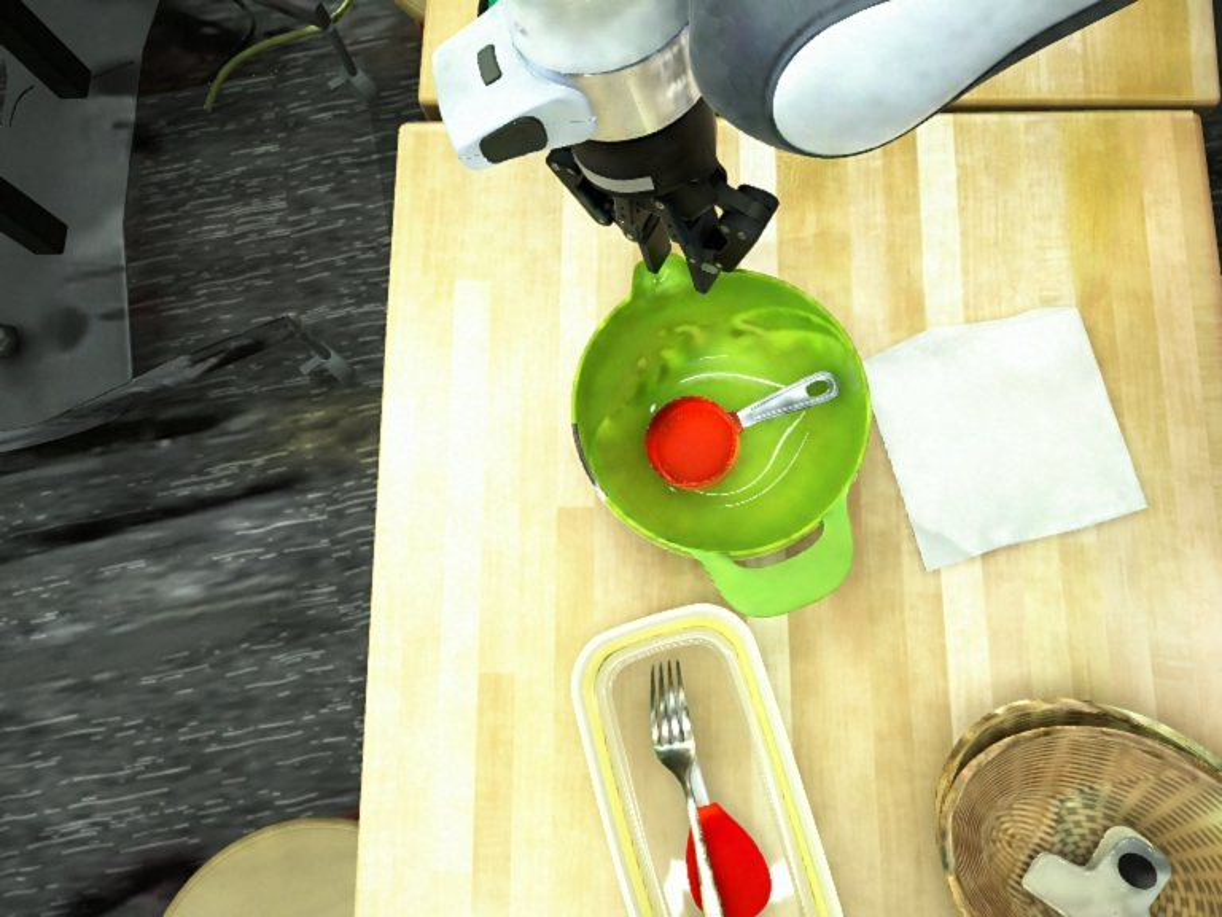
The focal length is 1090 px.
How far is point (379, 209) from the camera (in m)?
1.883
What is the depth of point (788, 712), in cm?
72.1
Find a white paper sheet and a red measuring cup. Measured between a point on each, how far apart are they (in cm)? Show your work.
White paper sheet: at (961, 467), depth ≈ 74.7 cm
Red measuring cup: at (710, 440), depth ≈ 74.7 cm
Gap in the image plane ≈ 17.4 cm
Depth gap = 74.7 − 74.7 = 0.0 cm
Total distance = √(gap in the image plane² + depth gap²) = √(17.4² + 0.0²) = 17.4 cm
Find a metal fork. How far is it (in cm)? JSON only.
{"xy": [678, 755], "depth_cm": 69.6}
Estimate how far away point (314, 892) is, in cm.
102.0
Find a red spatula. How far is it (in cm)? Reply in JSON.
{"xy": [748, 892], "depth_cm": 69.0}
